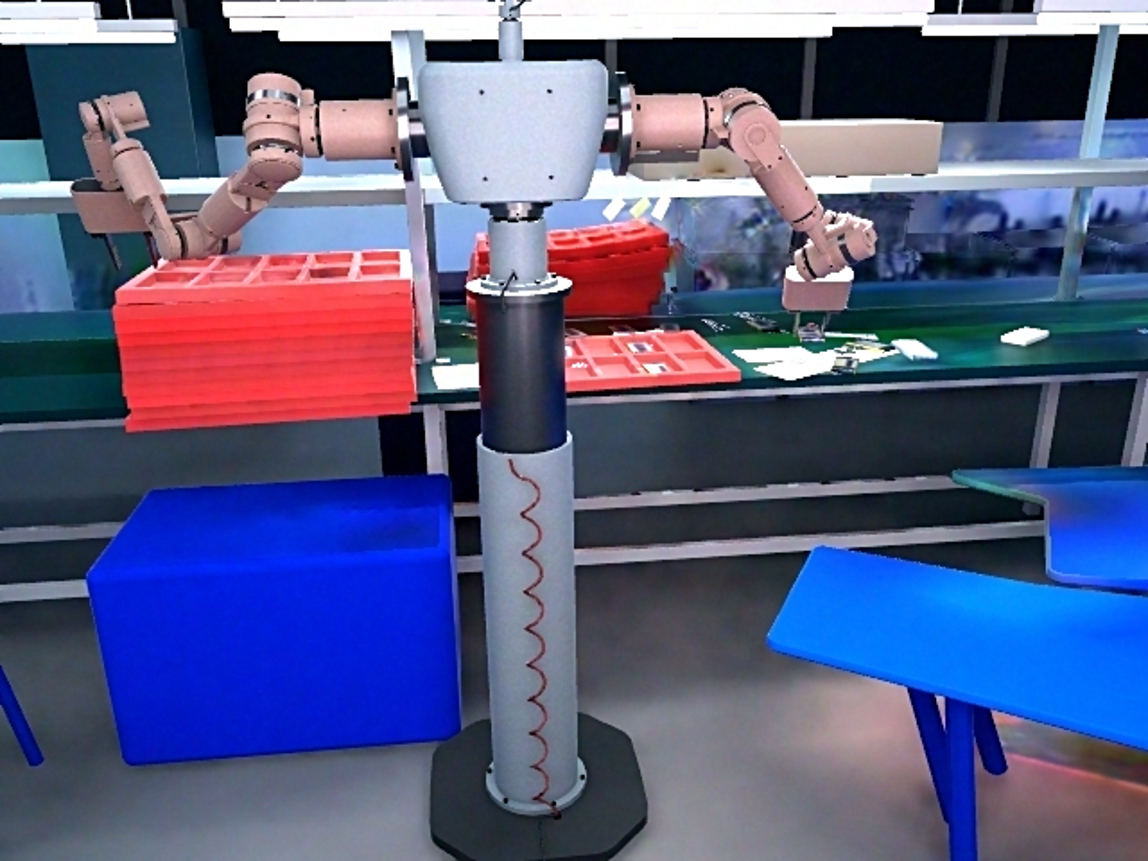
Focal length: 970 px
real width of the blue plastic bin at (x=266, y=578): 75 cm.
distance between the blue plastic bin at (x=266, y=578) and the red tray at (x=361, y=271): 69 cm.
